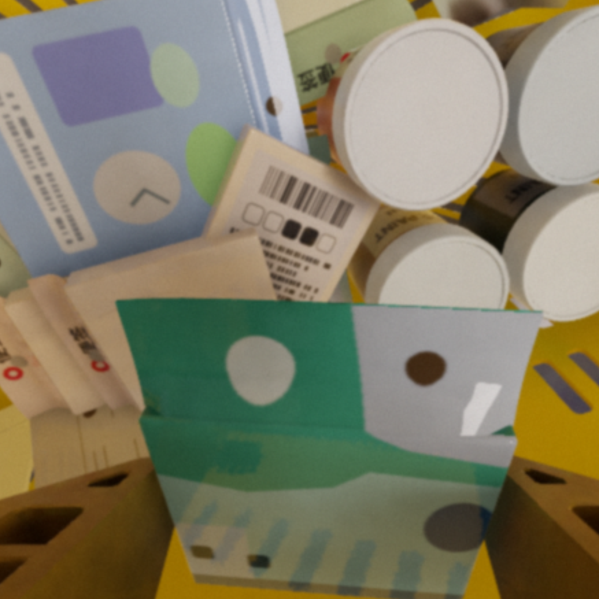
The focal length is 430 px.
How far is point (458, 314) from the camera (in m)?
0.062
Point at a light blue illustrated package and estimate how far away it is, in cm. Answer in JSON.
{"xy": [150, 148], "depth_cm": 14.4}
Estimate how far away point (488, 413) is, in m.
0.068
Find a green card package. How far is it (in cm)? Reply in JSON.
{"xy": [407, 480], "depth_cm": 7.4}
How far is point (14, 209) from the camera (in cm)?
14.2
